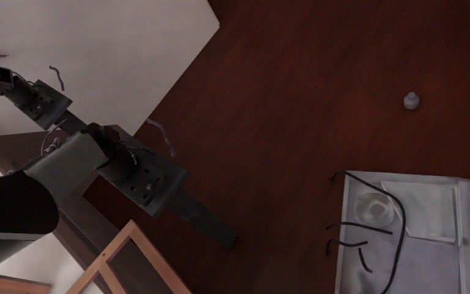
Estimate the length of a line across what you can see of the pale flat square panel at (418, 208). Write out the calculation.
Actual size ≈ 13.0 cm
Edge pixels: (417, 233), (420, 183)
Size in the image = √((420 − 417)² + (233 − 183)²) = 50 px
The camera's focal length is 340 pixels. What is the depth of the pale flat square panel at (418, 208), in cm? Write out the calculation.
Depth = focal length × actual size / size in the image = 340 × 13.0 / 50 = 88.4 cm
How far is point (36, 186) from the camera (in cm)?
33.0
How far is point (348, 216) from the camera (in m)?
0.950
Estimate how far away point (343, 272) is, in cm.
88.8
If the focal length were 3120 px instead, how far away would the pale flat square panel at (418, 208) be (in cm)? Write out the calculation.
Depth = focal length × actual size / size in the image = 3120 × 13.0 / 50 = 811.2 cm
